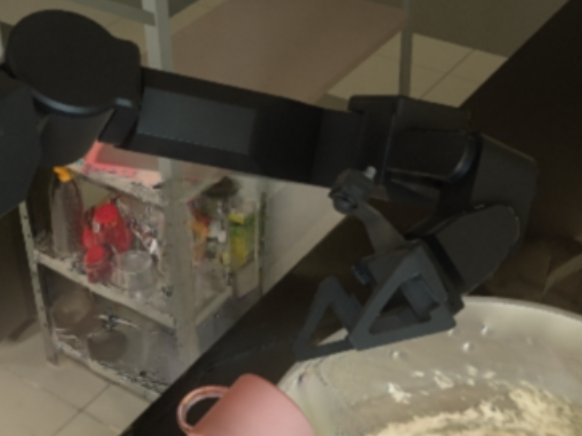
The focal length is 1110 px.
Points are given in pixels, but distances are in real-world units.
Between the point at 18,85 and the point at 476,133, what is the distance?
1.321 ft

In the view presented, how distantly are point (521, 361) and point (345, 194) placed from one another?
34.3cm

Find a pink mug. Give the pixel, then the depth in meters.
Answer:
(274, 425), 0.810 meters

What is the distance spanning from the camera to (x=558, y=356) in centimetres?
112.2

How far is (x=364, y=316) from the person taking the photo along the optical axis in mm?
839

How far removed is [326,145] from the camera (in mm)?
1208

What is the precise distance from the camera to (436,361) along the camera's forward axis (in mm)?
1155

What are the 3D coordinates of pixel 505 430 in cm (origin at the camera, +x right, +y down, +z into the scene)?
(22.5, 22.3, 119.9)

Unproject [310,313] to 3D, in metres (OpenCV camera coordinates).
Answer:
(0.016, 0.080, 0.941)

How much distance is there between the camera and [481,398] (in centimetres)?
118.7

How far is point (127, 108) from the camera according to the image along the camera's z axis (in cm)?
104.1

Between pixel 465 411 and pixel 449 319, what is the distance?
14.89 inches

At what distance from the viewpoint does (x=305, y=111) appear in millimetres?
1185

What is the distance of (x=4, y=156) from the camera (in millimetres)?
974
